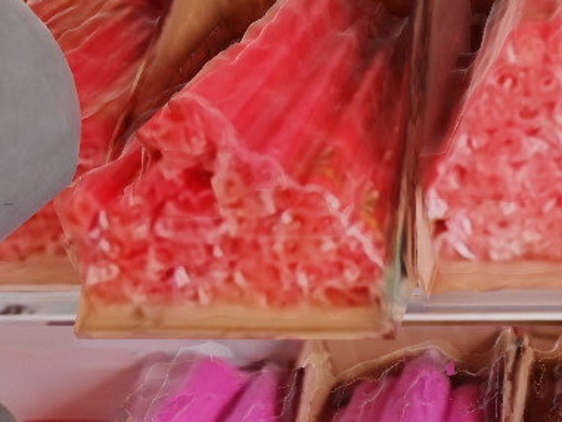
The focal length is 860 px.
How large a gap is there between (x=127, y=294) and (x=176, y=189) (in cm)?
11.1

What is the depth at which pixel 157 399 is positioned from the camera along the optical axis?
3.714 feet

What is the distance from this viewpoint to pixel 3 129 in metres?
0.28

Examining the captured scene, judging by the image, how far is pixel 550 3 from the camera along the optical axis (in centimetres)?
54.9

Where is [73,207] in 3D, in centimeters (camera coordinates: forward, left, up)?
(65.3, 15.1, 0.3)

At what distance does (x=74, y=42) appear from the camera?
32.62 inches

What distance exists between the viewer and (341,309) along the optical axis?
0.62m

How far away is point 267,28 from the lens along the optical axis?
0.69 metres

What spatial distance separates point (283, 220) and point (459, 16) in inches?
11.44

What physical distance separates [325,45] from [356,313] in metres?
0.24

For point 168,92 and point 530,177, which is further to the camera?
point 168,92

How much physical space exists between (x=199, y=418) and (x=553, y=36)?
733 millimetres

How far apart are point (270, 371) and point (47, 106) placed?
36.03 inches

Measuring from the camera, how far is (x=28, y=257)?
81.6 centimetres

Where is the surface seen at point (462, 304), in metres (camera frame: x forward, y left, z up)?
(0.610, -0.130, -0.067)

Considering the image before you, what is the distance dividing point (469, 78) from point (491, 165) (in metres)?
0.12

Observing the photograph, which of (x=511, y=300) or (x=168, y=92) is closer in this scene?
(x=511, y=300)

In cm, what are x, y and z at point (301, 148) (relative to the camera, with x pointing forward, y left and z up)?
(60.0, -1.5, 4.4)

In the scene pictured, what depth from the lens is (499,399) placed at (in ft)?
3.11

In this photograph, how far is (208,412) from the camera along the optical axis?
110.1cm
